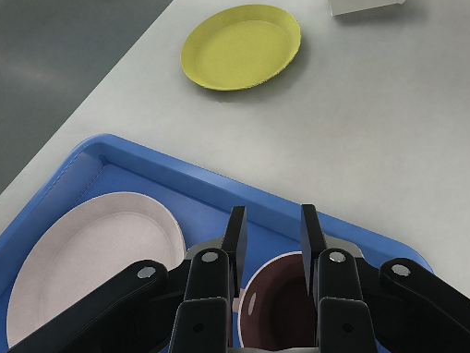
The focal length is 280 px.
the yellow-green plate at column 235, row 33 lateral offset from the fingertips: Left 6.1 cm
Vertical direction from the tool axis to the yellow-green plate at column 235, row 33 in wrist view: Up
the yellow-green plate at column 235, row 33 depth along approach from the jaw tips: 38.2 cm
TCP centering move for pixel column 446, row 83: Right 21.3 cm, then up 5.0 cm
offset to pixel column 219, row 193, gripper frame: Left 5.9 cm, then down 5.7 cm, then forward 15.2 cm
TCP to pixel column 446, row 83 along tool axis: 24.4 cm
